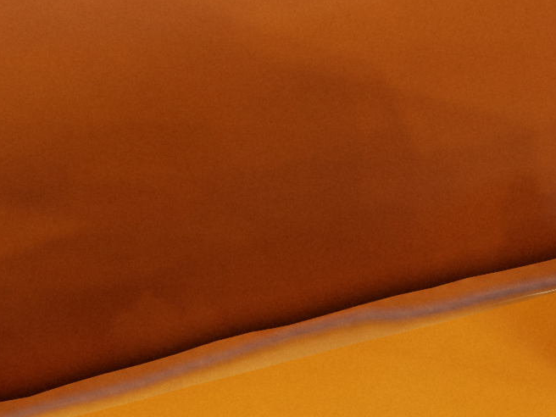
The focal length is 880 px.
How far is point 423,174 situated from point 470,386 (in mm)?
24

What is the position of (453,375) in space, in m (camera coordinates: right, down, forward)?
(0.018, 0.017, 0.094)

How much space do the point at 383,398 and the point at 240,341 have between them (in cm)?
1.7

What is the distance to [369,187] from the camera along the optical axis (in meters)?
0.102

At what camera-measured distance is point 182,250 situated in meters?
0.100

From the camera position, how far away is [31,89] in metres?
0.096

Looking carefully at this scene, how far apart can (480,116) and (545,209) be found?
0.013 meters

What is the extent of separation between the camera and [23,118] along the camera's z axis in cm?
9.6

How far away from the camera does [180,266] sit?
0.327 feet

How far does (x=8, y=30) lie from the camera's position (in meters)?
0.096

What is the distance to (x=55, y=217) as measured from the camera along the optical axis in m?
0.098

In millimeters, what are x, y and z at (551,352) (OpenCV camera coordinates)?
(29, 15, 95)

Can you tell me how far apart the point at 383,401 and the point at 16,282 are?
0.138 ft

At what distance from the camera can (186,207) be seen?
9.9 centimetres

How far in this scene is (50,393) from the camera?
0.290ft

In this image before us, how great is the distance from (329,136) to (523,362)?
0.105 feet

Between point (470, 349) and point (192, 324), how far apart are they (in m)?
0.031

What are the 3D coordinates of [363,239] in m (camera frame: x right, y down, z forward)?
(0.010, 0.004, 0.102)
